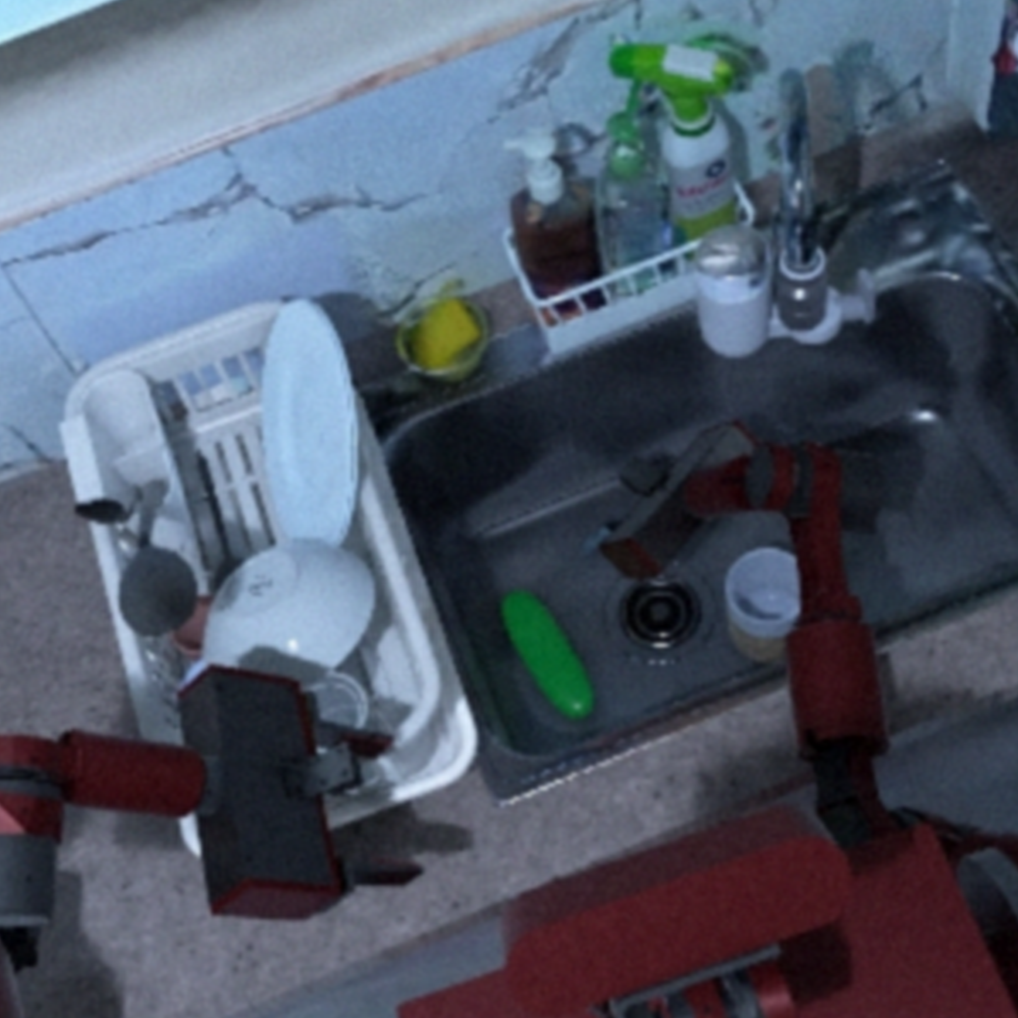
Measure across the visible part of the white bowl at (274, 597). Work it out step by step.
Physical span ~ 11.9 cm
Edges: (218, 595), (367, 627)
Span in the image = sqrt((367 - 218)**2 + (627 - 595)**2) = 152 px
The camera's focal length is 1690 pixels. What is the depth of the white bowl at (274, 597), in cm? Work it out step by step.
Depth = focal length * physical span / span in the image = 1690 * 11.9 / 152 = 132.3 cm
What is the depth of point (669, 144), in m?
1.47
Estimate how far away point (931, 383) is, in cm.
170.6
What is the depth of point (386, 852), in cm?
137.4
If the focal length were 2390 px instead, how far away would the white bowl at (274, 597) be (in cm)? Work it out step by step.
Depth = focal length * physical span / span in the image = 2390 * 11.9 / 152 = 187.1 cm
